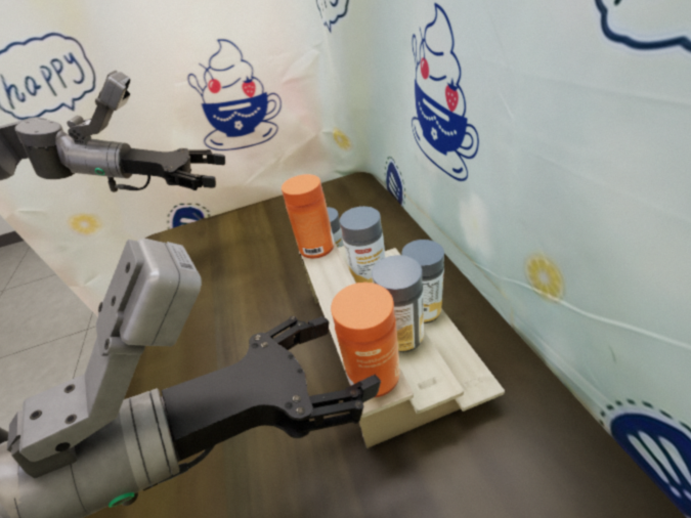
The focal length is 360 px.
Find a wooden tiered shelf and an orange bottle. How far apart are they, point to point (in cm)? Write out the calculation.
Wooden tiered shelf: at (437, 368), depth ~ 40.0 cm
Orange bottle: at (321, 242), depth ~ 49.6 cm
Gap in the image plane ~ 20.1 cm
Depth gap = 49.6 - 40.0 = 9.6 cm
Straight-line distance = sqrt(gap in the image plane**2 + depth gap**2) = sqrt(20.1**2 + 9.6**2) = 22.3 cm
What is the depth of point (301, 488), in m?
0.406
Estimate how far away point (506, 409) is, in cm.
43.6
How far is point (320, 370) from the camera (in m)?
0.517
